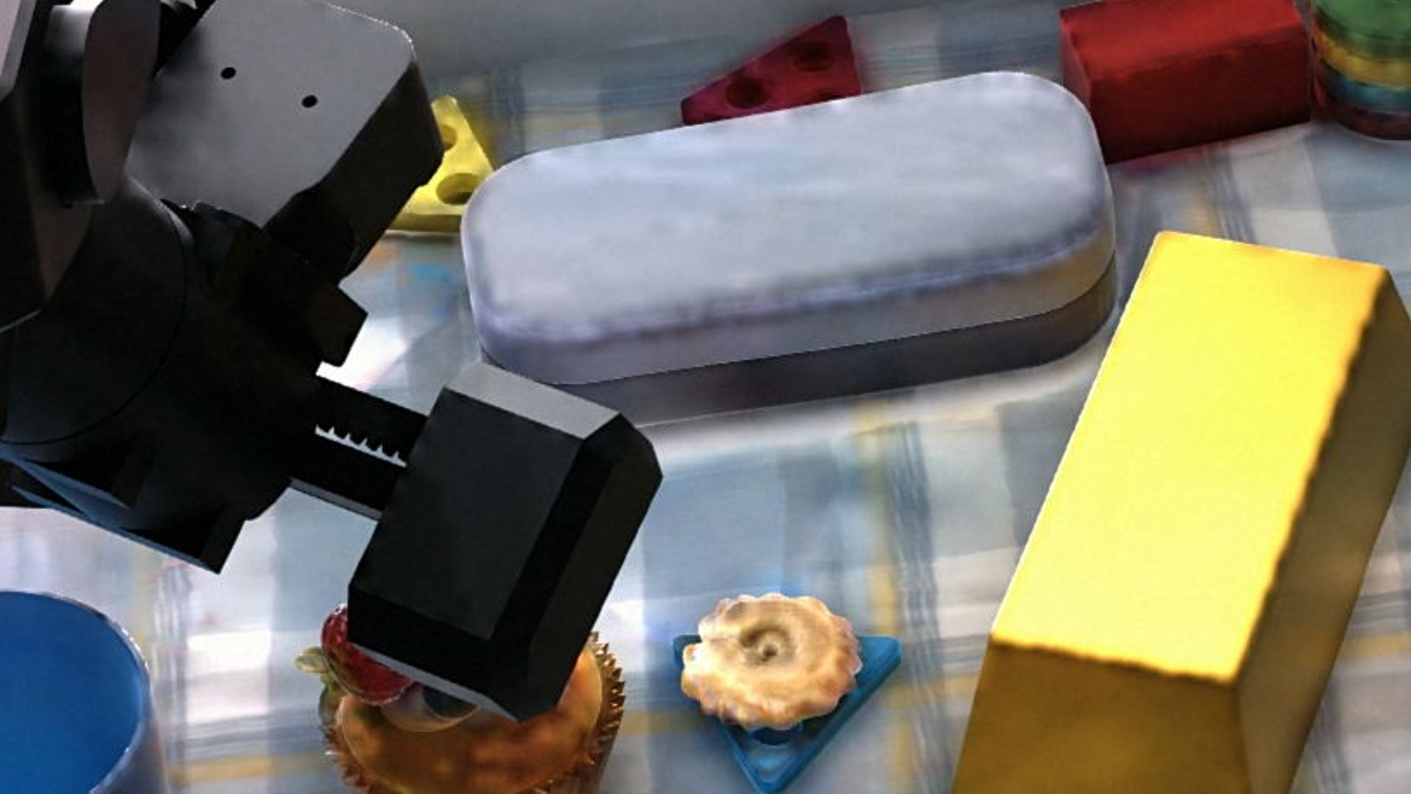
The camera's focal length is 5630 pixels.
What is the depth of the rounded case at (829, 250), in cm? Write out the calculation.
Real size ≈ 15.8 cm
Edge pixels: (472, 312), (1113, 202)
Size in the image = √((1113 − 472)² + (312 − 202)²) = 650 px
Distance from the camera = focal length × real size / size in the image = 5630 × 15.8 / 650 = 136.9 cm
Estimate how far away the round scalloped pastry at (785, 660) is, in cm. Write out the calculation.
Real size ≈ 4.0 cm
Edge pixels: (684, 666), (858, 657)
Size in the image = √((858 − 684)² + (666 − 657)²) = 174 px
Distance from the camera = focal length × real size / size in the image = 5630 × 4.0 / 174 = 129.4 cm
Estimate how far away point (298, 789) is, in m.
1.30
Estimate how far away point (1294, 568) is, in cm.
127.5
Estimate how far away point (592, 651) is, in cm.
128.1
